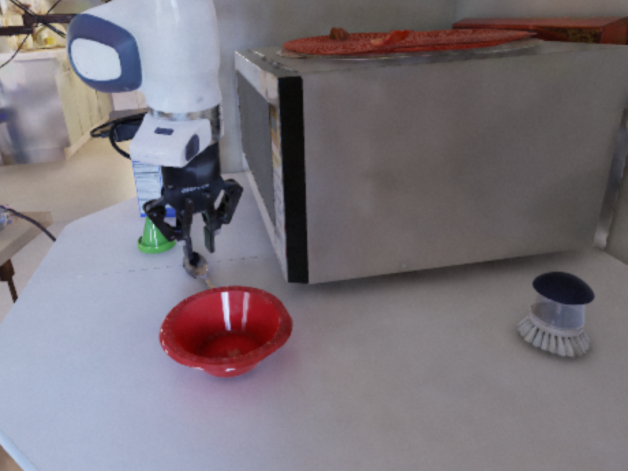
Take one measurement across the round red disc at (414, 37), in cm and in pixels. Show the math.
Physical size: about 39.0 cm
Endpoints: (285, 48), (514, 30)
Size in the image = sqrt((514 - 285)^2 + (48 - 30)^2) = 230 px
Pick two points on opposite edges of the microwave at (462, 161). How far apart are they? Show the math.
Physical size: about 57.3 cm
Endpoints: (243, 166), (611, 158)
Size in the image = sqrt((611 - 243)^2 + (166 - 158)^2) = 368 px
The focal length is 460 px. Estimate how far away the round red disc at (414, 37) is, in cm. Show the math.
Depth = focal length * physical size / size in the image = 460 * 39.0 / 230 = 78.0 cm
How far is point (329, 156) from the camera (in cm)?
56.8
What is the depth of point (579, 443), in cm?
41.1
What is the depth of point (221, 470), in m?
0.406
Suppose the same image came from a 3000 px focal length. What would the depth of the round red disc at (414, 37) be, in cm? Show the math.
Depth = focal length * physical size / size in the image = 3000 * 39.0 / 230 = 508.7 cm
